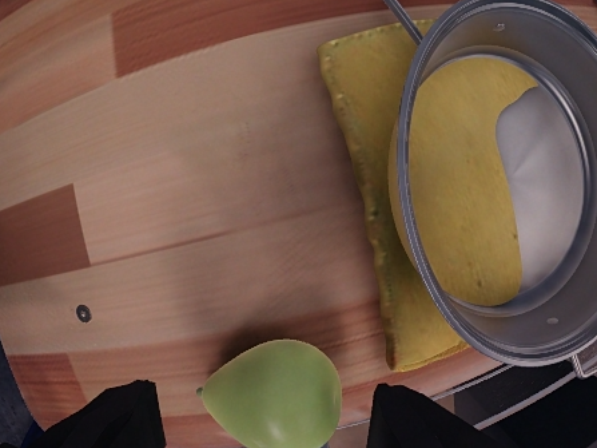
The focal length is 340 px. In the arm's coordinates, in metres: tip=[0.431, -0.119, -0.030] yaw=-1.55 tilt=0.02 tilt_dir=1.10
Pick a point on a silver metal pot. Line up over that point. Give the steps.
Silver metal pot: pixel (560, 127)
Spot straight below the gripper: (268, 366)
Gap right in the image ~ 0.105 m
Gap up in the image ~ 0.080 m
Image right, in the arm's axes = (cos(yaw), sin(yaw)) = (cos(-1.55), sin(-1.55)) = (0.021, -1.000)
Image up, in the arm's axes = (-sin(yaw), cos(yaw)) = (1.000, 0.021)
Move = gap right * image right + gap up * image up = 0.105 * (0.021, -1.000) + 0.080 * (1.000, 0.021) = (0.082, -0.103) m
Goal = tip + move = (0.431, -0.119) + (0.082, -0.103) = (0.513, -0.222) m
Distance to move = sqrt(0.082**2 + (-0.103)**2) = 0.132 m
Already lined up (within 0.02 m)? 0.132 >= 0.02, so no
